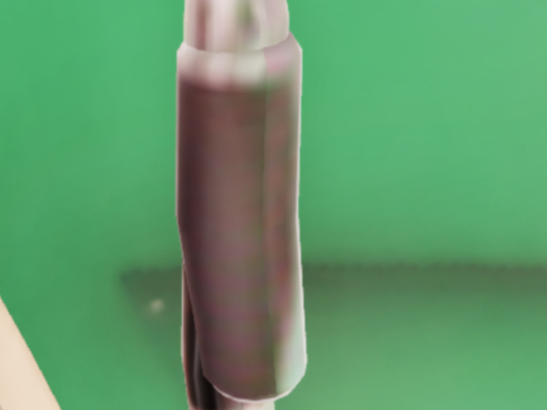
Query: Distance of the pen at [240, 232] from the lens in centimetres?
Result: 8.3 centimeters
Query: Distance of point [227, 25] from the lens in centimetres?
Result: 7.5 centimeters
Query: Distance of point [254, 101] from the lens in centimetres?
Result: 7.7 centimeters
